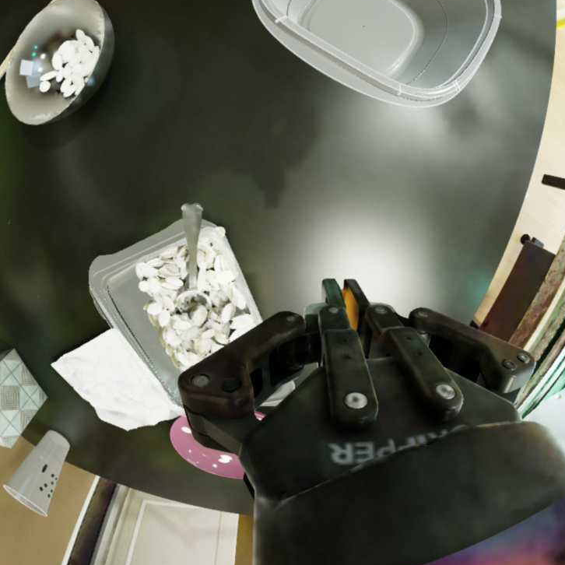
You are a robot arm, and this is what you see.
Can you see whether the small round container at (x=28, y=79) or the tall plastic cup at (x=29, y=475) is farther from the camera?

the tall plastic cup

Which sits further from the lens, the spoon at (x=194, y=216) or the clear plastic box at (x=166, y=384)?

the clear plastic box

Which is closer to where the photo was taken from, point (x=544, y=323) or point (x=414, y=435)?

point (x=414, y=435)

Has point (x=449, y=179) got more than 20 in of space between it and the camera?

no

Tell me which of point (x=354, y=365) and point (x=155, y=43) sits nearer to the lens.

point (x=354, y=365)

